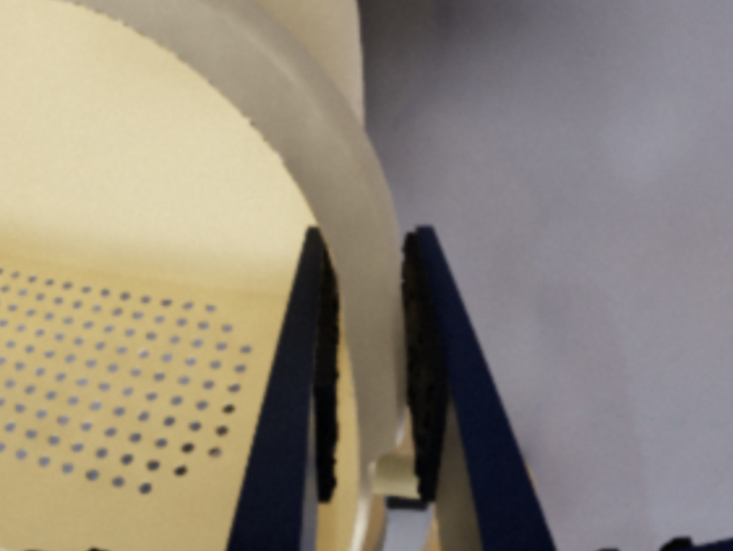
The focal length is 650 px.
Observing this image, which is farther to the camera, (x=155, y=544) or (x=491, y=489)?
(x=155, y=544)

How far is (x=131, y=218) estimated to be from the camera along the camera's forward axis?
0.33 metres

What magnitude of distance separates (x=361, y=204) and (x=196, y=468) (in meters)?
0.20

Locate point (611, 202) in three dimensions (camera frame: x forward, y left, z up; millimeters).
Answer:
(310, -125, 35)

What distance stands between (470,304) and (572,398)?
10.9cm

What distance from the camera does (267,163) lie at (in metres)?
0.29

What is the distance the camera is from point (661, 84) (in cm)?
26.7

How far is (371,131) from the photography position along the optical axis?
0.30 metres

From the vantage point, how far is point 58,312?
12.05 inches

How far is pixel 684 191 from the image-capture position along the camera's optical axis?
0.30 m

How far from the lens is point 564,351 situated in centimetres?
38.0

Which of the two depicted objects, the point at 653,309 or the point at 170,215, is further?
the point at 653,309

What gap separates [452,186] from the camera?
0.32 m

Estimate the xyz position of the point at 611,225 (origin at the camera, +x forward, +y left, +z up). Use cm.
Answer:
(31.9, -12.8, 2.4)

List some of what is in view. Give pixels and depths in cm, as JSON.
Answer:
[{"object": "medium cream basket", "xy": [230, 50], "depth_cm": 7.6}]

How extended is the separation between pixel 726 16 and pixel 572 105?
3.33 inches

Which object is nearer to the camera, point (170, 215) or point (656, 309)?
point (170, 215)

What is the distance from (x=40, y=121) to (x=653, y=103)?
303 mm
